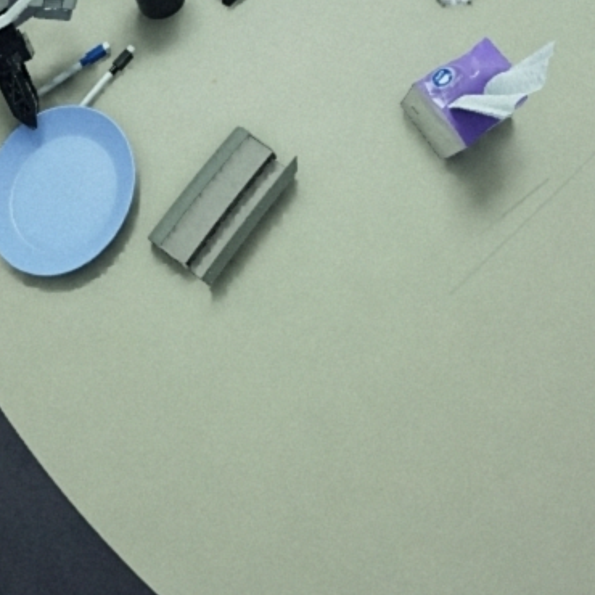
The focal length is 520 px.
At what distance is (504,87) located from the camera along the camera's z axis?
0.470 meters

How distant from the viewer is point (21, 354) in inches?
20.45

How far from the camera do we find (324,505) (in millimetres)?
521

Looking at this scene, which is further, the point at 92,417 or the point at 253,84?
the point at 253,84

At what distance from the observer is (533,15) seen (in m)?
0.596

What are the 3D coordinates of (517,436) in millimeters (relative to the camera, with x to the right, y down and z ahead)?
(247, 163, 538)

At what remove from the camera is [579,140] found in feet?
1.902

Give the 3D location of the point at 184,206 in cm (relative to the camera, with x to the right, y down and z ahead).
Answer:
(-11.7, -9.0, 51.3)

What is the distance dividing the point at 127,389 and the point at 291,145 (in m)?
0.316

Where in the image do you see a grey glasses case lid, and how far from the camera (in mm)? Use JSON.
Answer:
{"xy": [256, 196], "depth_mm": 546}

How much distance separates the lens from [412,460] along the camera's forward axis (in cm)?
53.0

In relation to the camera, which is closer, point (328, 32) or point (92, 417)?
point (92, 417)

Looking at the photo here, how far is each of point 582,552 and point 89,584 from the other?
127.0cm

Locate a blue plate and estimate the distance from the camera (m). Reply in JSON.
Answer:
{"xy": [79, 205], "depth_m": 0.534}

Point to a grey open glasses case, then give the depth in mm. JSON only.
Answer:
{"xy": [237, 156], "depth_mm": 525}

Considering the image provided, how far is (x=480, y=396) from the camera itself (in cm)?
54.1

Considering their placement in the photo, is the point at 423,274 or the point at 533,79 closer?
the point at 533,79

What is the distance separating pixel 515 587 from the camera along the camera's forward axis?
1.704ft

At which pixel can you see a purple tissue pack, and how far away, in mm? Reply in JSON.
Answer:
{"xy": [484, 97], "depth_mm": 462}

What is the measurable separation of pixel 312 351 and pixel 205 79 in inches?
13.07

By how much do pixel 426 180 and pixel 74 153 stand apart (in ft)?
1.331
